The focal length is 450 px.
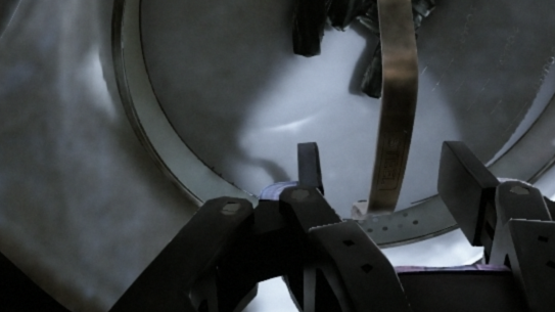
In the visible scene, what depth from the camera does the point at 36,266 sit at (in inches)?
5.85

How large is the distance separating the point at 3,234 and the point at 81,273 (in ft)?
0.12

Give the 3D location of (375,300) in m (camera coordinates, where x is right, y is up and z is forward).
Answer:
(0.017, -0.025, 0.077)

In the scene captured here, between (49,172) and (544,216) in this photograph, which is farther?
(49,172)

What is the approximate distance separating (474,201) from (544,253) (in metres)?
0.04

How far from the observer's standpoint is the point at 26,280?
0.648ft

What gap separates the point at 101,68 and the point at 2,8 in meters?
0.12

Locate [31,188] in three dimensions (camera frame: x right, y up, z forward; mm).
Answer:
(-79, -11, 151)

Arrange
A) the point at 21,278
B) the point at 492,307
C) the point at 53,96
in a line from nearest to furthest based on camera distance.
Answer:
1. the point at 492,307
2. the point at 53,96
3. the point at 21,278

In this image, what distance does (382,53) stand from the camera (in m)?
0.15

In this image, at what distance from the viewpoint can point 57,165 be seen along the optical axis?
0.16 m

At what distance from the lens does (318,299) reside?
3.93 inches

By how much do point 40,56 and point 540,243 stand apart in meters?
0.14

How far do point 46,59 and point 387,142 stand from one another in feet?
0.38

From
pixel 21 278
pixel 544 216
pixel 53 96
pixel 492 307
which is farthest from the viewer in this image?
pixel 21 278

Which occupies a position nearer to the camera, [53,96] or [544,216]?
[544,216]

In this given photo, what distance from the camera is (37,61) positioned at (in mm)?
137

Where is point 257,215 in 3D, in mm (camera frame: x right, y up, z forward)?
(-5, -16, 123)

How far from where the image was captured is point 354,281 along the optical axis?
82mm

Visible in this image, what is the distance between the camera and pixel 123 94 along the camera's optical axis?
0.20 metres

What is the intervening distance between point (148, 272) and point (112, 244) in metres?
0.10

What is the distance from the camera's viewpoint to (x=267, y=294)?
0.25 metres

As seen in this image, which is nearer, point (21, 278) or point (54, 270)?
point (54, 270)
